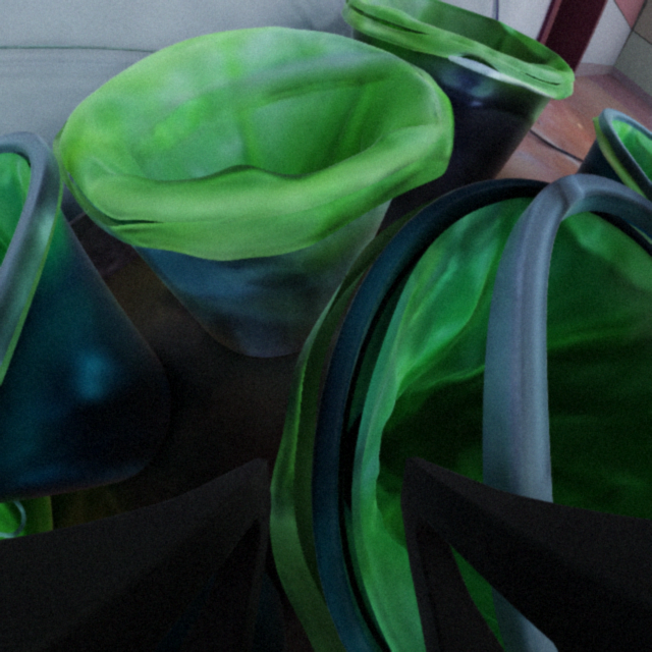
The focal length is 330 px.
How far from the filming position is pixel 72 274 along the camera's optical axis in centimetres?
14.9

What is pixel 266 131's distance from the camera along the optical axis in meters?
0.313

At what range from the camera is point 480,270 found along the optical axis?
14.3 centimetres

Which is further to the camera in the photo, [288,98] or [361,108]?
[288,98]

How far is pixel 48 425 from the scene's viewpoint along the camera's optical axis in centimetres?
12.8

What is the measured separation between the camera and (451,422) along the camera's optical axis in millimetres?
341

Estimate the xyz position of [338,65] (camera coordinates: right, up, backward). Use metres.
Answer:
(0.011, 0.234, -0.234)

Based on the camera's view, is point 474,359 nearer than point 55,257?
No

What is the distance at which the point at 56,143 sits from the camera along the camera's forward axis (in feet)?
0.491

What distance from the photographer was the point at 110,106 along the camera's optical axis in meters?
0.176

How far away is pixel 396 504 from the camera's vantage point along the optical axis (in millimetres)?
288

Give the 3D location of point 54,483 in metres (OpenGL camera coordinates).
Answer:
(-0.185, -0.107, -0.153)

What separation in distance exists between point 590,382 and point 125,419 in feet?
1.202

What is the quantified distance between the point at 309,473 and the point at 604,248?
19.1 centimetres

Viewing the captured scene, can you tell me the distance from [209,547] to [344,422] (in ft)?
0.209

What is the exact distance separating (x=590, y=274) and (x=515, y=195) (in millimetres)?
79

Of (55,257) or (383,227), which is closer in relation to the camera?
(55,257)
